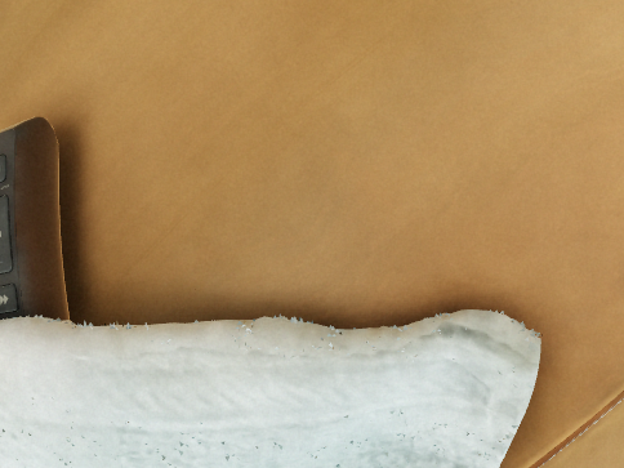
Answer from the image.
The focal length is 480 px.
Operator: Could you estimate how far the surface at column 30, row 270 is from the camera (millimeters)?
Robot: 121 millimetres
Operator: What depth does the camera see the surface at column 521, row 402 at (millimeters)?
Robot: 96 millimetres
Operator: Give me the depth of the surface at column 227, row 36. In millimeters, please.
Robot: 133 millimetres
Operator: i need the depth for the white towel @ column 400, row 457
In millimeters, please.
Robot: 115 millimetres
